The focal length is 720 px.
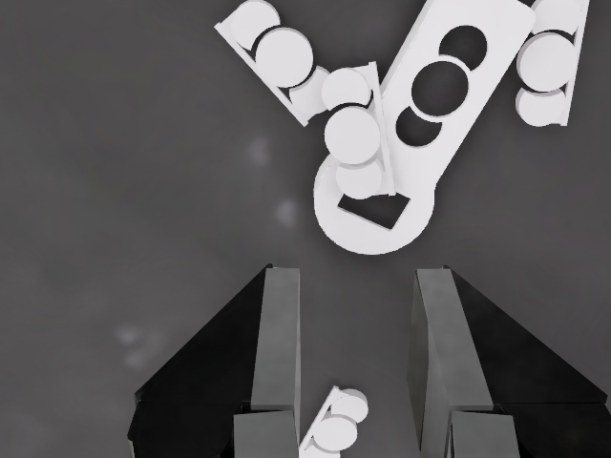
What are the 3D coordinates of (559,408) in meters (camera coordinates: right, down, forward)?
(0.035, 0.025, 0.099)

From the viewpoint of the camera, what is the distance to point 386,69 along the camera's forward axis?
13.9cm

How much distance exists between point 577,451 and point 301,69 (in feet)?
0.27

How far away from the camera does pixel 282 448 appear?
9.2 cm

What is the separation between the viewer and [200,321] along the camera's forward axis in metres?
0.17

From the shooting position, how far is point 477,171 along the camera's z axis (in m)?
0.15

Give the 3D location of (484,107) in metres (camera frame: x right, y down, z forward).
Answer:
(0.035, -0.024, 0.143)

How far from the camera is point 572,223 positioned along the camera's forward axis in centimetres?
15.5

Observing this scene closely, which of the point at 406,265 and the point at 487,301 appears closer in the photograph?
the point at 487,301

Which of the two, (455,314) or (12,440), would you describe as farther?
(12,440)

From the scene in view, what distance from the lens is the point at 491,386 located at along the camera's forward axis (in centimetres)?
10.3

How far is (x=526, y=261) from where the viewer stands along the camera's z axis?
0.16 meters

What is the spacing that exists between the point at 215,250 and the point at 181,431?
66 millimetres

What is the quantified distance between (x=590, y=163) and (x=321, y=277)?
0.06m

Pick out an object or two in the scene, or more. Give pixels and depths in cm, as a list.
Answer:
- small white triple disc (536, 65): 13.6 cm
- white perforated slab (344, 225): 14.8 cm

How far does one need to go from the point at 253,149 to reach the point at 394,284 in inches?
1.75

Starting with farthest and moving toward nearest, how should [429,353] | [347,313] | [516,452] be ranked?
[347,313], [429,353], [516,452]

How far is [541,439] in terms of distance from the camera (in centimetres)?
9.4
